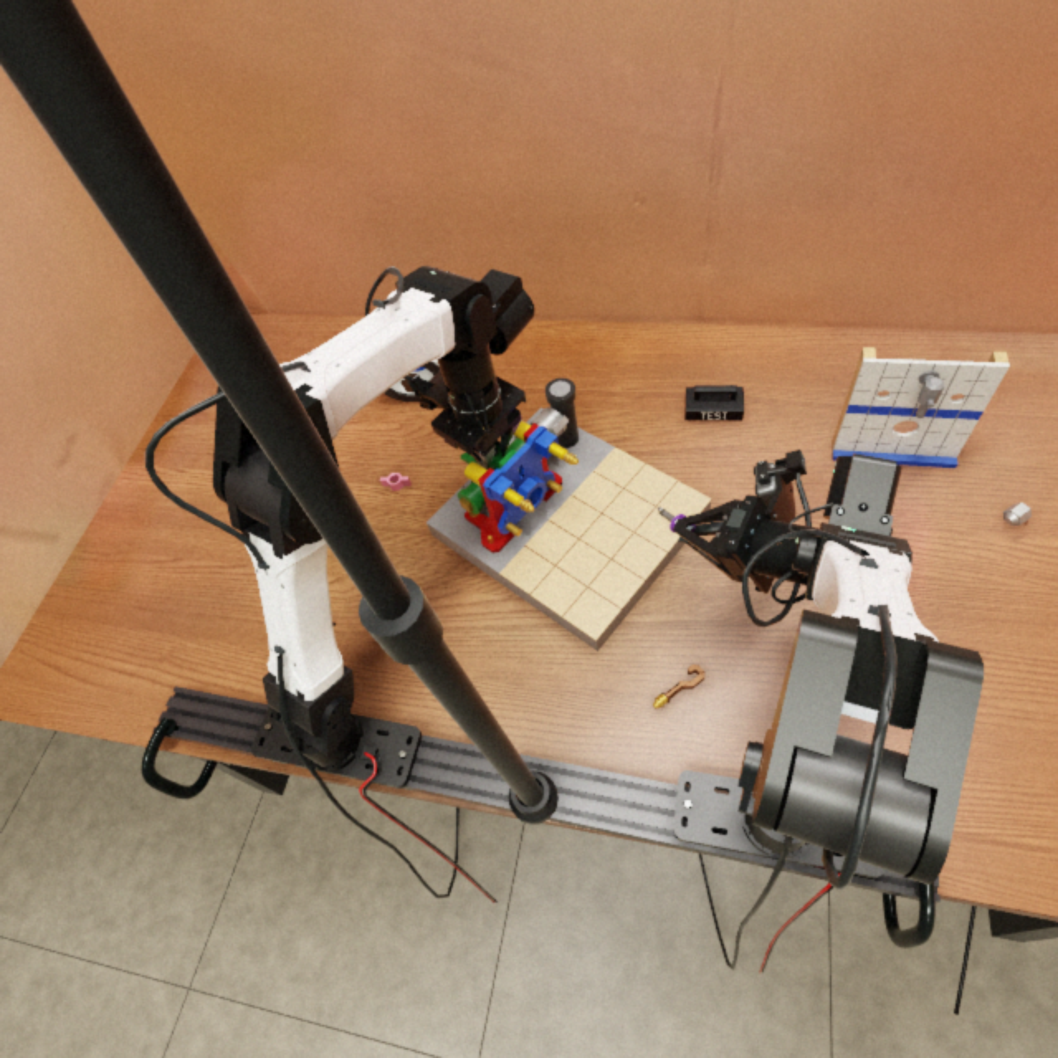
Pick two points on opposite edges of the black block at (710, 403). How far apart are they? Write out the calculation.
Real size ~ 8.5 cm
Edges: (684, 403), (743, 403)
Size in the image = 743 - 684 = 59 px
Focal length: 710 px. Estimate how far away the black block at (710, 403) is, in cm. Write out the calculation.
Depth = focal length * real size / size in the image = 710 * 8.5 / 59 = 102.3 cm
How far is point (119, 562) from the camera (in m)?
1.074
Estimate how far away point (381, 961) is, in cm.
138.9
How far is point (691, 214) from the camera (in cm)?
100.9
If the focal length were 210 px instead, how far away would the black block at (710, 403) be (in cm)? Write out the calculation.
Depth = focal length * real size / size in the image = 210 * 8.5 / 59 = 30.3 cm
